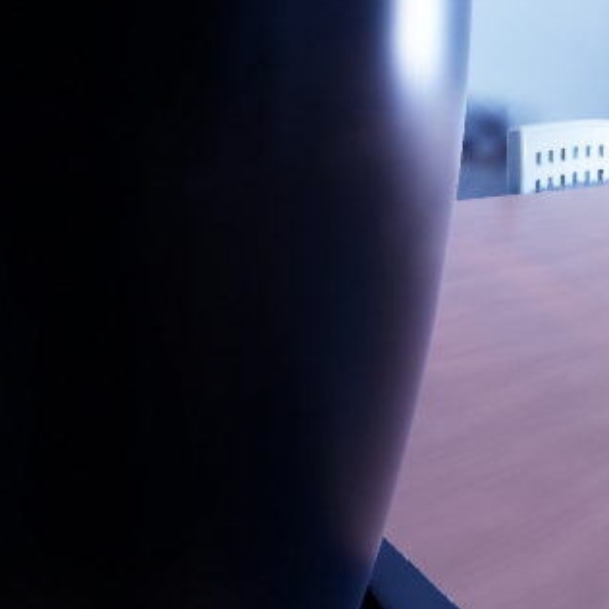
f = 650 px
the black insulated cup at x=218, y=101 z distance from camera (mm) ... 28
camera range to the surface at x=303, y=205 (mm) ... 33
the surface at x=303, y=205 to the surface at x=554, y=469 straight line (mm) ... 305
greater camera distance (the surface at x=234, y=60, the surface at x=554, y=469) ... surface at x=554, y=469
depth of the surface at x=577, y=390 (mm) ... 360
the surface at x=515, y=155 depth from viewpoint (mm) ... 709
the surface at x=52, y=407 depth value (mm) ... 33
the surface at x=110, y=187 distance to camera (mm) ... 28
